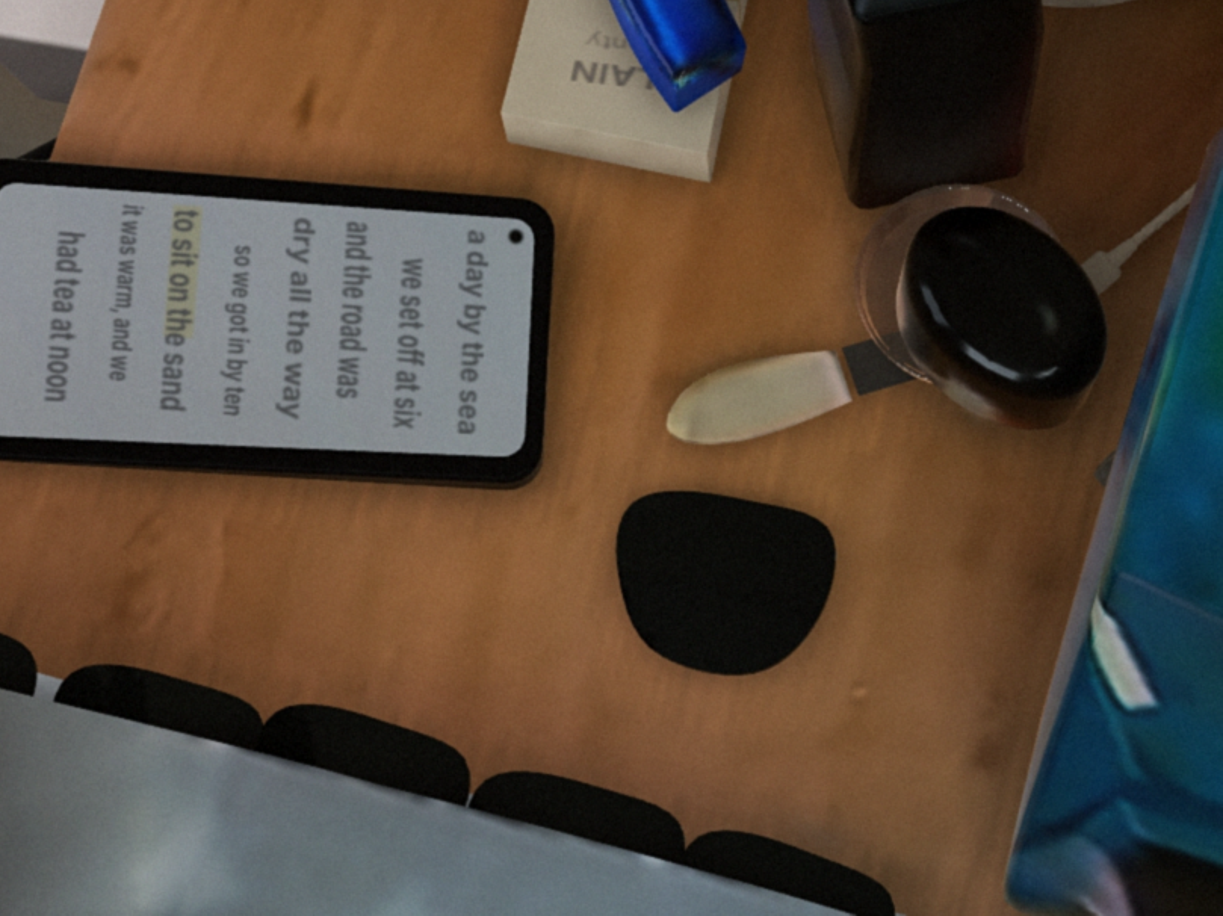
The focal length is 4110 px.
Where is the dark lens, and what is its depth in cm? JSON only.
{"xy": [756, 599], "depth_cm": 106.0}
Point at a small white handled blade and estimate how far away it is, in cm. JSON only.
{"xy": [718, 395], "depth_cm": 108.1}
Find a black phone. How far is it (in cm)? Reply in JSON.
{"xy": [422, 369], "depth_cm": 108.2}
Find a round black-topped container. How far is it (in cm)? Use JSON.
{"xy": [1004, 339], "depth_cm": 104.2}
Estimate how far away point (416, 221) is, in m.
1.095
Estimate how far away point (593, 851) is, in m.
0.985
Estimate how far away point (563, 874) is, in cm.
98.3
